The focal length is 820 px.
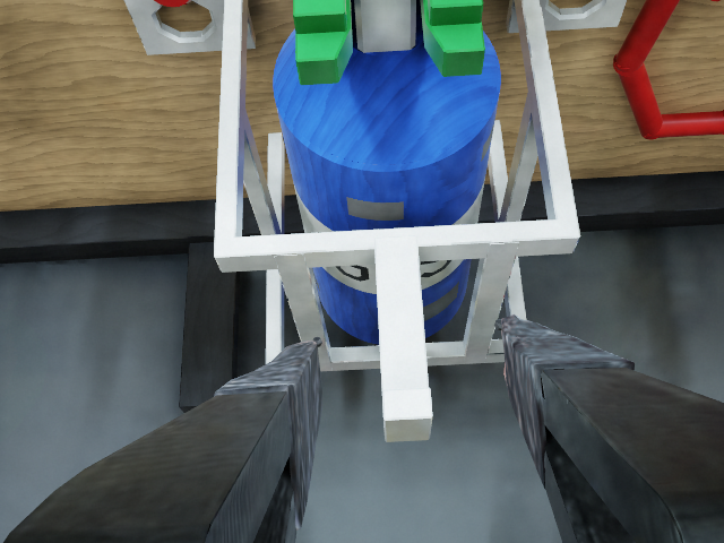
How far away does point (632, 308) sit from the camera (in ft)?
0.860

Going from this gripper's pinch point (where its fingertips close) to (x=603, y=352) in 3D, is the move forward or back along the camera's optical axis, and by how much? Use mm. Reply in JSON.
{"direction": "back", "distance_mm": 29}

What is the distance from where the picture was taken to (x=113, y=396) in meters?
0.257

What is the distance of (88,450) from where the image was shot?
0.250 meters

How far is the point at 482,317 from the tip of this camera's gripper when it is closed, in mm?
40

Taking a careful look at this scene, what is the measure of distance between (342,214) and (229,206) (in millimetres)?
24

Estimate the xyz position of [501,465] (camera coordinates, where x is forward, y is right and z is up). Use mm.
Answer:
(242, 41, -58)

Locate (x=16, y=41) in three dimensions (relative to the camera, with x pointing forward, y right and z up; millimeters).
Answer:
(202, -85, 57)

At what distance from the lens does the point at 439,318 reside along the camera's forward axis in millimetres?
221

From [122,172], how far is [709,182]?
0.189 metres

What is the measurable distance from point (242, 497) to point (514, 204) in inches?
5.22

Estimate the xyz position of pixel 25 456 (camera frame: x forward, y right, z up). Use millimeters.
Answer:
(250, -103, -57)

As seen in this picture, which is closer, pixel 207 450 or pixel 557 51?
pixel 207 450

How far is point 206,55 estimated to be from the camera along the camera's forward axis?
0.687ft

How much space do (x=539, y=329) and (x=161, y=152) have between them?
0.151 m

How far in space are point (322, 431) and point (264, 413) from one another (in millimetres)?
143

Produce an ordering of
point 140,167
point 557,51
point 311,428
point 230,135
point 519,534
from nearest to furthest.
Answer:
1. point 311,428
2. point 230,135
3. point 557,51
4. point 519,534
5. point 140,167

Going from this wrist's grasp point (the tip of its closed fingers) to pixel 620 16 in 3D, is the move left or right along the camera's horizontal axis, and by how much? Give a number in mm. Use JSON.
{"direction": "right", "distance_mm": 54}

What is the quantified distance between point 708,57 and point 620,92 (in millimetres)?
24

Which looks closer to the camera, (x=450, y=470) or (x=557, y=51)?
(x=557, y=51)

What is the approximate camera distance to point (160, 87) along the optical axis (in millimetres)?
220

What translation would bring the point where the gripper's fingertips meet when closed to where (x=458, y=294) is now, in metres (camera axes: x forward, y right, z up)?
(0.071, 0.018, 0.006)

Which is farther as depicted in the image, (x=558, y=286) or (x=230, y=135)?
(x=558, y=286)

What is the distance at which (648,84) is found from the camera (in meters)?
0.221

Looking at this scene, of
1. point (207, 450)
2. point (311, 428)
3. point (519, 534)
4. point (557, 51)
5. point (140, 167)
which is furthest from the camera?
point (140, 167)

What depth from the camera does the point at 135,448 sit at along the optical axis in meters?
0.099

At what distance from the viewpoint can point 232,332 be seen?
0.839 feet
